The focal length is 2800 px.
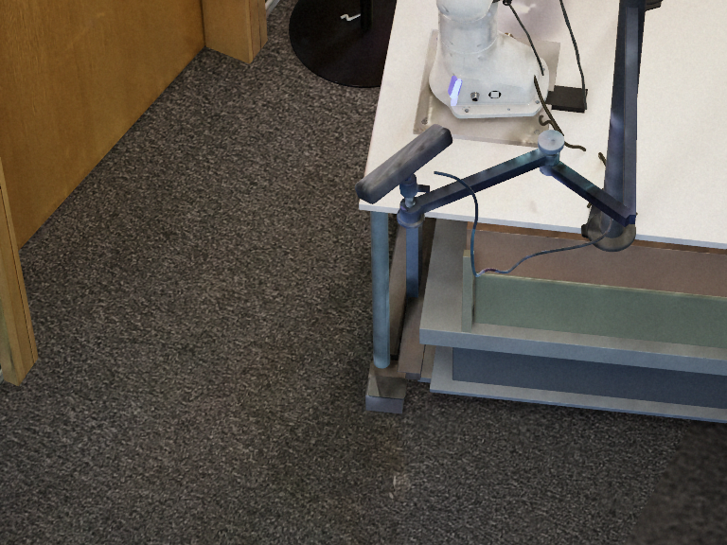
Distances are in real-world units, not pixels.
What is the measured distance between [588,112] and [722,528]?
0.902 m

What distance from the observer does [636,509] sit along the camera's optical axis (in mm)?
5555

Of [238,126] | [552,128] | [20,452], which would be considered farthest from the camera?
[238,126]

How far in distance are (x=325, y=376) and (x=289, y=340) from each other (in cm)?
11.9

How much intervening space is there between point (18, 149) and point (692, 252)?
1.440 meters

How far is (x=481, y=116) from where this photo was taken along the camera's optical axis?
5.206 meters

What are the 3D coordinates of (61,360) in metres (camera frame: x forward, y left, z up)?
(5.791, 0.626, -0.183)

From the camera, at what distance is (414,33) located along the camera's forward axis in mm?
5362

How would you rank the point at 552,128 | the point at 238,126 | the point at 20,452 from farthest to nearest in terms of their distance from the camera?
the point at 238,126 > the point at 20,452 > the point at 552,128

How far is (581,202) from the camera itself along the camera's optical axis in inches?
201.43

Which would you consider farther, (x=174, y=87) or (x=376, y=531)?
(x=174, y=87)

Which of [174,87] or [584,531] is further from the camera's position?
[174,87]

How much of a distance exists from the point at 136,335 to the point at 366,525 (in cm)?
66.9

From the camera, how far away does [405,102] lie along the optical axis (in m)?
5.262

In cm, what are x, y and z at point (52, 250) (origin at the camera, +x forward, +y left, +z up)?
(596.3, 66.3, 4.7)

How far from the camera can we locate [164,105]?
6.199m

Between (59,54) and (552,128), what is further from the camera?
(59,54)

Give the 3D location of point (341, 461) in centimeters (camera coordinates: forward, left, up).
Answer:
(563.3, 4.5, -38.0)

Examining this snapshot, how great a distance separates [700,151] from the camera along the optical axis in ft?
16.997

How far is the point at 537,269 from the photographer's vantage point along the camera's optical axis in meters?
5.339

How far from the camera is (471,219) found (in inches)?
201.27

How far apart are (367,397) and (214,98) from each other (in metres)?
0.913

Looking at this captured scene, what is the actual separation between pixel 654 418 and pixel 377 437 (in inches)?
22.24
